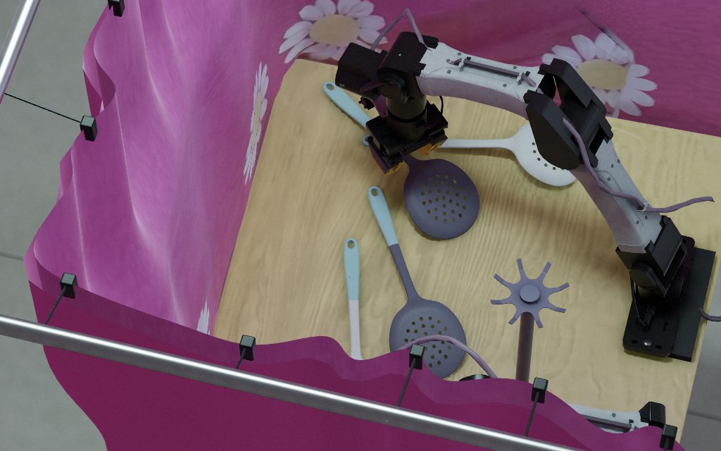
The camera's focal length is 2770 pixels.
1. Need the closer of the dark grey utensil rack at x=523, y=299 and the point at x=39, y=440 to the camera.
dark grey utensil rack at x=523, y=299
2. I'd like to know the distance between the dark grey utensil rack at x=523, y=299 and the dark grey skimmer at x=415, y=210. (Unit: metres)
0.54
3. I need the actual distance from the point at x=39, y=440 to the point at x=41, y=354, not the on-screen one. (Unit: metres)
0.17
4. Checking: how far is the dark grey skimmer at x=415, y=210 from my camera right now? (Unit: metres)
4.07
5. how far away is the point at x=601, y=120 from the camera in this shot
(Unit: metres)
3.76
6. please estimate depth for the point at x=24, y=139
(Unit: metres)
5.05
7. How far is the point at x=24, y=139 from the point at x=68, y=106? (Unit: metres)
0.11
